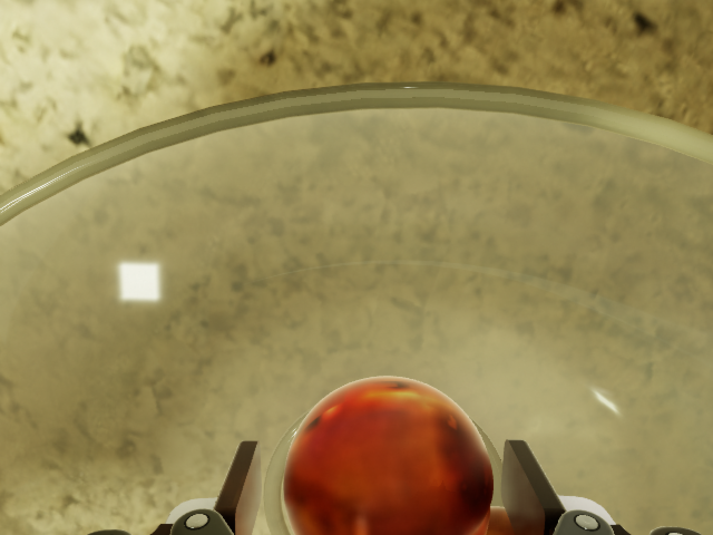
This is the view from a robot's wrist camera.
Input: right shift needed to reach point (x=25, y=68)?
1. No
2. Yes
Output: 1
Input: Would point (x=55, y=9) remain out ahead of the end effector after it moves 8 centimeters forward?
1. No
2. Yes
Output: 1
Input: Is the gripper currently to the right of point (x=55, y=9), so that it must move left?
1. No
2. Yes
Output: 2
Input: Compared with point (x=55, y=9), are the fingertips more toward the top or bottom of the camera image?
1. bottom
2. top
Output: 1
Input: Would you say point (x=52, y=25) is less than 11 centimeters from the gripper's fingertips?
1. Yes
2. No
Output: 2
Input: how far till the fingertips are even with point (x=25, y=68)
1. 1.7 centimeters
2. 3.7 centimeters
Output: 2
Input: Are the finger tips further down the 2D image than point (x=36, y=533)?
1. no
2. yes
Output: 1
